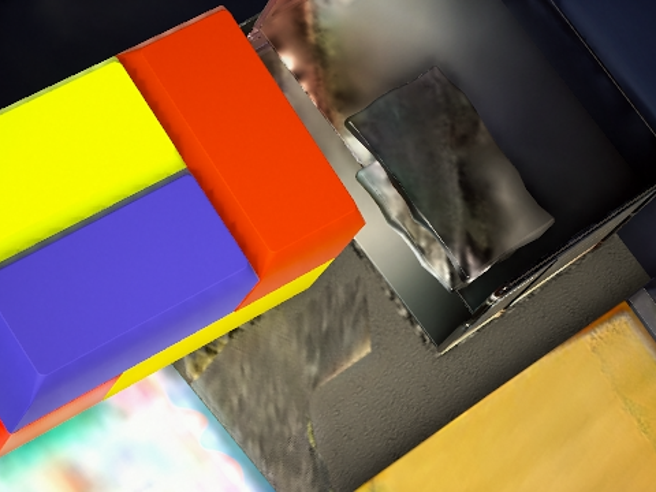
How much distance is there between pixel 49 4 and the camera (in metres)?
2.608

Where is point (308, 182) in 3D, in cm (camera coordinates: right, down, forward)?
(-1.4, -4.5, 179.8)

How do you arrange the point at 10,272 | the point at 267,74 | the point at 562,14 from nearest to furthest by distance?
1. the point at 10,272
2. the point at 267,74
3. the point at 562,14

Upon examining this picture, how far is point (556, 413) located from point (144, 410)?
0.309 meters

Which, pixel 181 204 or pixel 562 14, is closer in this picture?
pixel 181 204

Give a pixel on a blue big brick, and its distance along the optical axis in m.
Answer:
(71, 338), 1.694 m

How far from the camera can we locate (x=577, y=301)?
2006 mm

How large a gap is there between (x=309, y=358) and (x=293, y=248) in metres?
0.158

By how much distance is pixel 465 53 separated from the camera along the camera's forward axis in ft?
6.441

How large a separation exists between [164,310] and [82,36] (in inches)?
35.89

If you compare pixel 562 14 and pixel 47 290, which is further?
pixel 562 14

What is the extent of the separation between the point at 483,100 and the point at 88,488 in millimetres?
430

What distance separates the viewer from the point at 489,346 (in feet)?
6.451

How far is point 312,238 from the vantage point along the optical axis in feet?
5.865

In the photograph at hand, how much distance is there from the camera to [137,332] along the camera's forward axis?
1.717 meters

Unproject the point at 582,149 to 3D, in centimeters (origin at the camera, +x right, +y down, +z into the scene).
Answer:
(19.7, -7.5, 196.7)

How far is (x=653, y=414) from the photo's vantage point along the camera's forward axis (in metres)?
1.928

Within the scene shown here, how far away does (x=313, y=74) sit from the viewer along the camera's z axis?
75.20 inches
